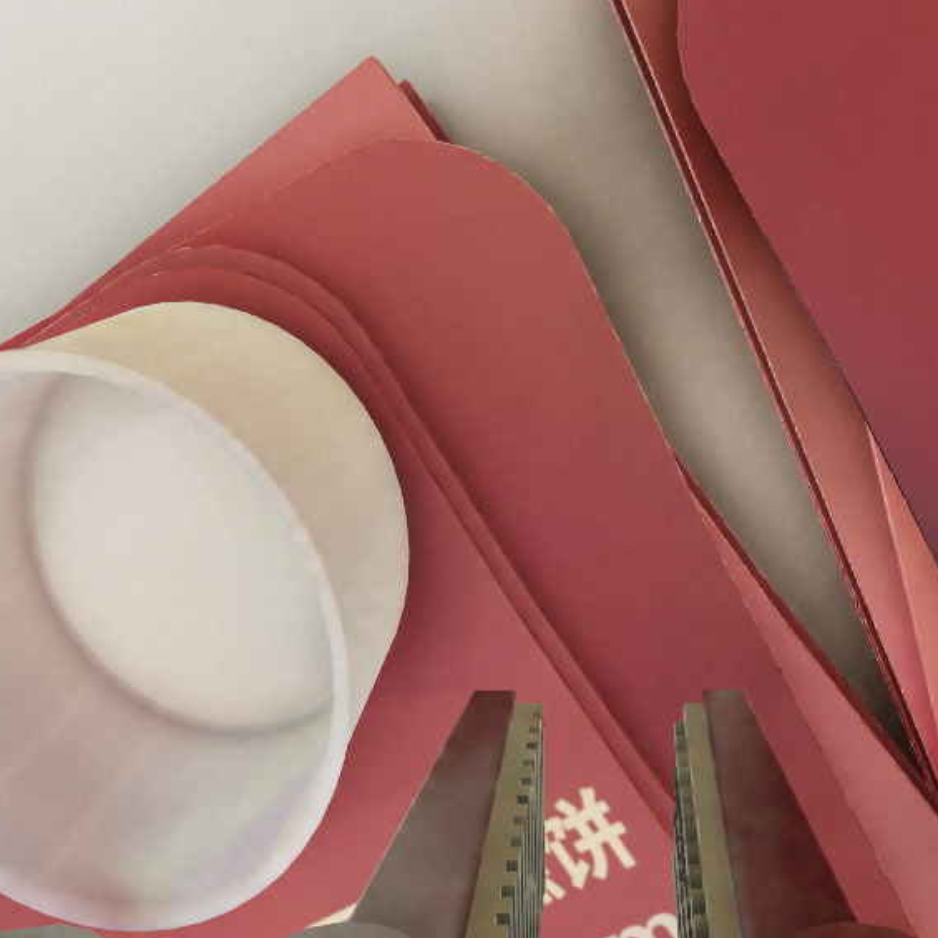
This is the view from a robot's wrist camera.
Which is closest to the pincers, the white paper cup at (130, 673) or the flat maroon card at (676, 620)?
The flat maroon card
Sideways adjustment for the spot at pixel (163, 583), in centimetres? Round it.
Left: 8 cm
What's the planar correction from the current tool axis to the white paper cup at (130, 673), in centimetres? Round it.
Left: 9 cm / down: 2 cm
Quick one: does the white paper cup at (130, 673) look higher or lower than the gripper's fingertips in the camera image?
Higher
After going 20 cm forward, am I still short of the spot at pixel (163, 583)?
No
